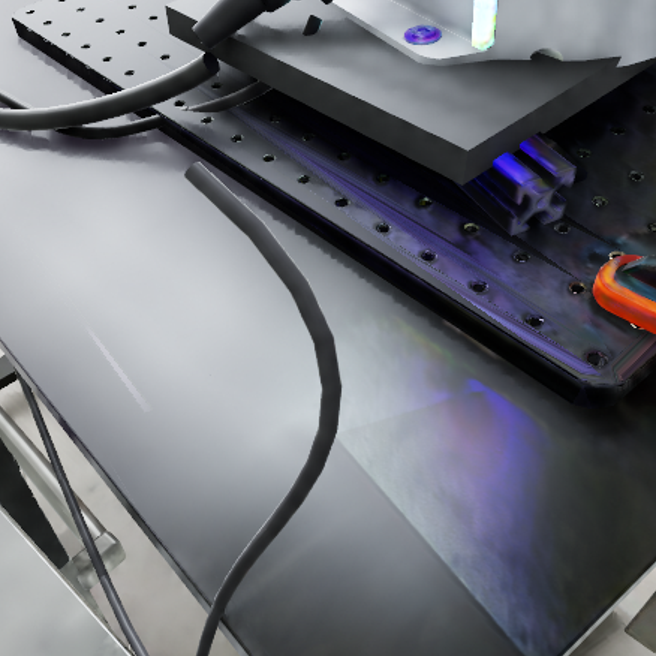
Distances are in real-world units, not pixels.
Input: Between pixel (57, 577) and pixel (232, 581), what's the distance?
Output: That's roughly 10.5 cm.
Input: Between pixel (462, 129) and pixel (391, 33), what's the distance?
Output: That's roughly 8.2 cm.
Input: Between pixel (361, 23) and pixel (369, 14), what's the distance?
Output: That's roughly 0.7 cm.
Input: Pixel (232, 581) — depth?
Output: 19.5 cm or so.
